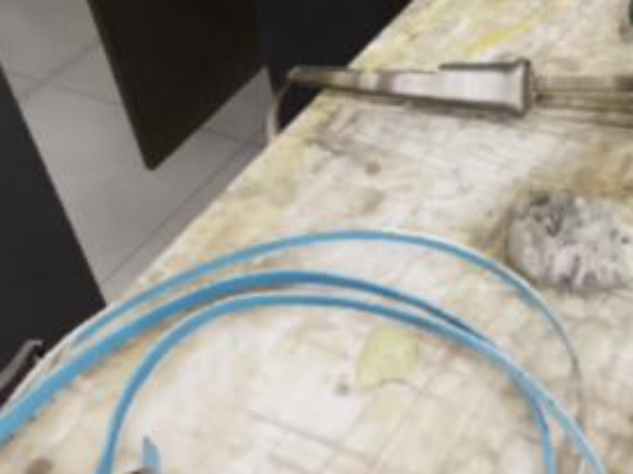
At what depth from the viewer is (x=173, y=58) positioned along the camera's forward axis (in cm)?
175.0

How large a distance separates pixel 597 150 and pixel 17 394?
258mm

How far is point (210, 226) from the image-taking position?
0.433 metres

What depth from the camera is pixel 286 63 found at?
100.7 cm

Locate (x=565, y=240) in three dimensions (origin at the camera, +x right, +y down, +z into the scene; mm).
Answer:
(95, 1, 368)

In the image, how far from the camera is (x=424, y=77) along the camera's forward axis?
460mm

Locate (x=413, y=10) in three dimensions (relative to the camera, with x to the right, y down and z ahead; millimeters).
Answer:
(54, -125, 536)

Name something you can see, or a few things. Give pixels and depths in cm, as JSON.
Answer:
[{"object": "grey steel wool ball", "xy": [576, 233], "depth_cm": 36.6}]

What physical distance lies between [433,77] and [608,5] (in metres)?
0.127

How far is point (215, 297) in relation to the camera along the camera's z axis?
402 millimetres

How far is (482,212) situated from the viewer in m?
0.414

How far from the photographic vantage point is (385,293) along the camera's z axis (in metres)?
0.386

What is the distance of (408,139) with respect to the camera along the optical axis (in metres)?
0.456
